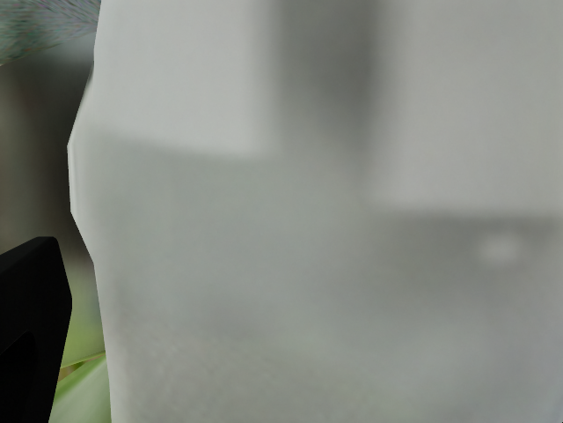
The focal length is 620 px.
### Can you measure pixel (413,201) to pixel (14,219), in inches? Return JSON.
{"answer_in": 3.6}

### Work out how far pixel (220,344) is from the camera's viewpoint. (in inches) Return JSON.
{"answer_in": 3.7}

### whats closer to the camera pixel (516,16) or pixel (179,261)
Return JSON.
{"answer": "pixel (516,16)"}

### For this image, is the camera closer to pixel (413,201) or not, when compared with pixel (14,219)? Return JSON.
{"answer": true}

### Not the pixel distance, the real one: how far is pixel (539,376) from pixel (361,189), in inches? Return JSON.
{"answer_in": 1.4}

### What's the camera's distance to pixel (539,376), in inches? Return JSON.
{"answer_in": 3.3}

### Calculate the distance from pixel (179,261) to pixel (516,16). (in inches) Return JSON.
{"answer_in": 2.1}

